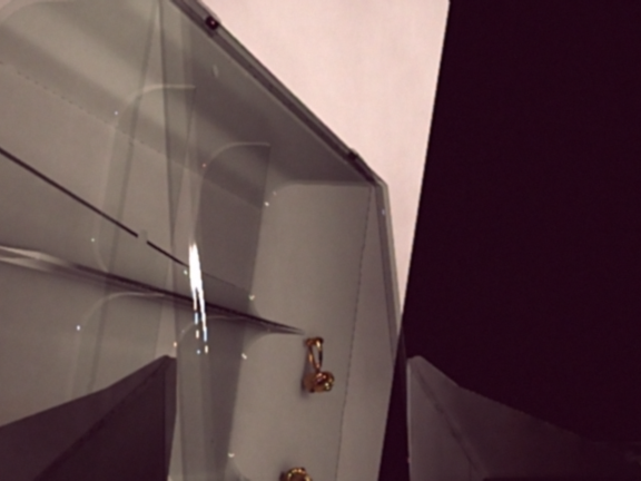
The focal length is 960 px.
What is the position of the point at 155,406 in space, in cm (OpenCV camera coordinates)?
(-2.9, 2.9, 16.7)

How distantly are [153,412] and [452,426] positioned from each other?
0.189 feet

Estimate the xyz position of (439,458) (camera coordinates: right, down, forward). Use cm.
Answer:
(1.8, 3.2, 14.2)

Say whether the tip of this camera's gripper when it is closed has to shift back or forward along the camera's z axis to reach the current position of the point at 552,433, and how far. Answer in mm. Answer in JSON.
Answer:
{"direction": "back", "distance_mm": 60}

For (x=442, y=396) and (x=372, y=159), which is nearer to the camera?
(x=442, y=396)

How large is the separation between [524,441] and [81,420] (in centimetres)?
6.3

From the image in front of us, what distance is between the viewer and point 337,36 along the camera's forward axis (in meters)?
0.46

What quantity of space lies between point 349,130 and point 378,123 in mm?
51

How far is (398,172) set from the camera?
580 mm

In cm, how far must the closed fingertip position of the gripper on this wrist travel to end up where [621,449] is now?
27.6

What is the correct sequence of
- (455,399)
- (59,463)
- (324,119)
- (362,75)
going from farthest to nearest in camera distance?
(362,75), (324,119), (455,399), (59,463)

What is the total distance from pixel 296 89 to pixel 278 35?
3.0 cm

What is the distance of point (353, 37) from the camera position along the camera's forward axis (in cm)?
47.8

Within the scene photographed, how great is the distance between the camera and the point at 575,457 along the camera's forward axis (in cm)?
11.8

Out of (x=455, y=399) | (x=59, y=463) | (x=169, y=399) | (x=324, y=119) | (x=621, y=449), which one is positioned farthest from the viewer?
(x=324, y=119)

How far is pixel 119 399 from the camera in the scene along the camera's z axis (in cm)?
15.2

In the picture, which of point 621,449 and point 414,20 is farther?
point 414,20

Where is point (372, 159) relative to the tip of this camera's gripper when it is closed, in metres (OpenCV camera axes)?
(0.034, -0.081, 0.337)

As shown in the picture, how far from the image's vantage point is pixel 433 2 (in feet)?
2.06

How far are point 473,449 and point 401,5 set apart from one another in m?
0.47

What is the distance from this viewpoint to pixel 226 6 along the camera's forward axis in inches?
13.46

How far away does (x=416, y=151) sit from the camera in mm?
617

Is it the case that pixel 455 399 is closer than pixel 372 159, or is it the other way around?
pixel 455 399

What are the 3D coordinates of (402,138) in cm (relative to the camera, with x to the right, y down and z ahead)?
(5.0, -6.2, 58.1)

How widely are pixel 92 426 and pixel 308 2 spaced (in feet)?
1.02

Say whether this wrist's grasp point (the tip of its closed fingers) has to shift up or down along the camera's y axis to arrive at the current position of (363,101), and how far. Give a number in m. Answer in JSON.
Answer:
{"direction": "up", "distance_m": 0.109}

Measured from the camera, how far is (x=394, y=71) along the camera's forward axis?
553mm
